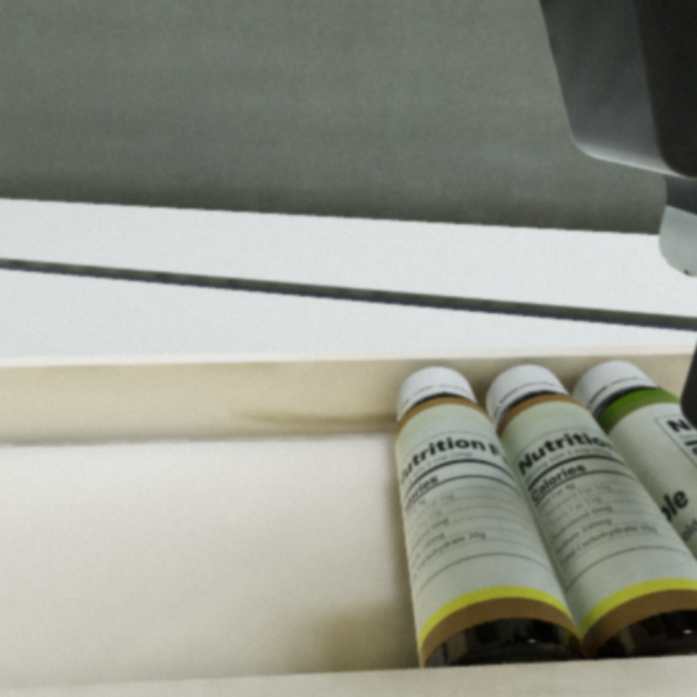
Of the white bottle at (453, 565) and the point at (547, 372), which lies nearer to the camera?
white bottle at (453, 565)

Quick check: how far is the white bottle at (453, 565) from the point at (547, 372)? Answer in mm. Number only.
70

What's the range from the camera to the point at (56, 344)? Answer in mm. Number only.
213

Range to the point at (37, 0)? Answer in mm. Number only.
462

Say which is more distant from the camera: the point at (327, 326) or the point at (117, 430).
point at (327, 326)

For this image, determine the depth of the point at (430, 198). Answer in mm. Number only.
439

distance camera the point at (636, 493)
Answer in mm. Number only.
89

